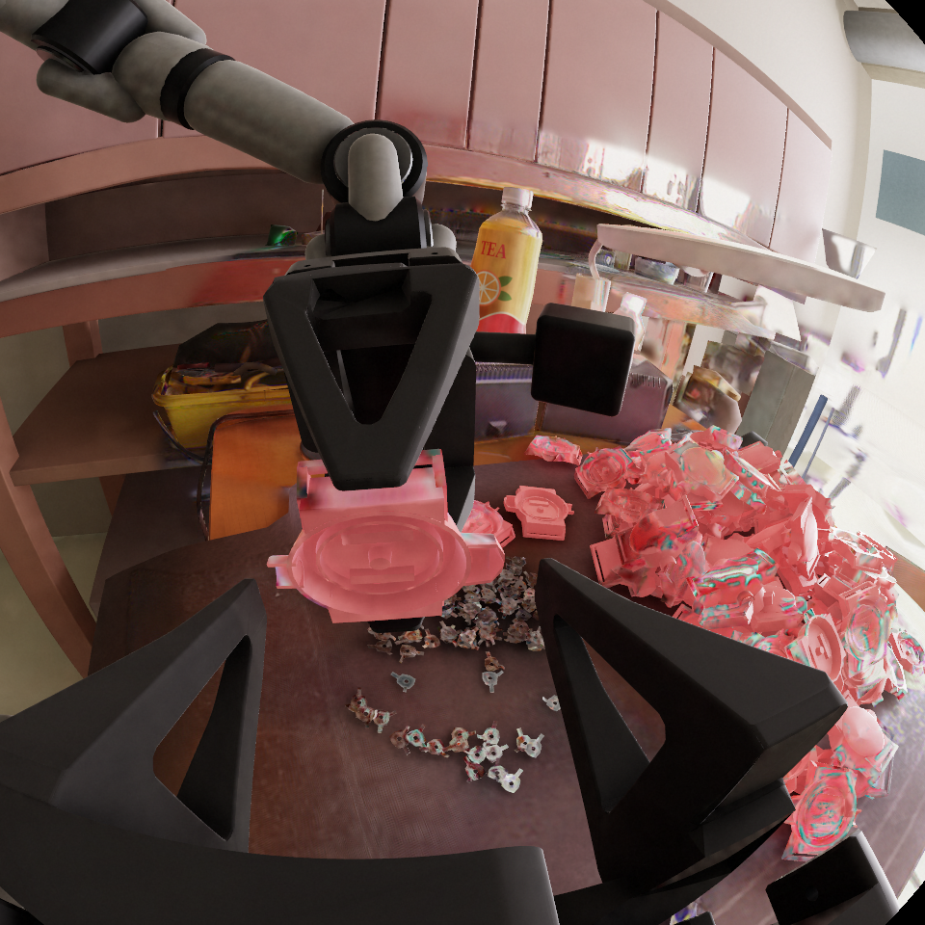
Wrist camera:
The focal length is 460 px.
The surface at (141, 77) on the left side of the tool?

yes

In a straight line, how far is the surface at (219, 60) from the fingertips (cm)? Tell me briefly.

Around 34.9 cm, I'd say.

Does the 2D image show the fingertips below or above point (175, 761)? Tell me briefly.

The fingertips appear above point (175, 761) in the 2D image.

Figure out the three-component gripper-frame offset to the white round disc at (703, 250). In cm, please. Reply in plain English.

9.7 cm to the right, 8.8 cm up and 3.9 cm forward, gripper frame.

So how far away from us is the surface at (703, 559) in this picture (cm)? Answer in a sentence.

It's 27.3 cm away.

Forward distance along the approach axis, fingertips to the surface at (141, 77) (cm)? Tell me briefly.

Still 22.6 cm.

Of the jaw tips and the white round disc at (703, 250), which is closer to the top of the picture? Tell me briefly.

The white round disc at (703, 250) is nearer the top of the picture than the jaw tips.

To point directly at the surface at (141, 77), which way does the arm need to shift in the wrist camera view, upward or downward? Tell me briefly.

Direction: up.

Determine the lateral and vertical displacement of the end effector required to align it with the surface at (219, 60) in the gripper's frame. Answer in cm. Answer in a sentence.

The sideways and vertical offset from the gripper's axis to the surface at (219, 60) is 11.5 cm to the left and 23.4 cm up.

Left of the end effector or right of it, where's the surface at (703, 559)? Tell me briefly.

Right!

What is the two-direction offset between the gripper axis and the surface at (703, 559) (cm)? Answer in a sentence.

The sideways and vertical offset from the gripper's axis to the surface at (703, 559) is 21.8 cm to the right and 10.4 cm down.

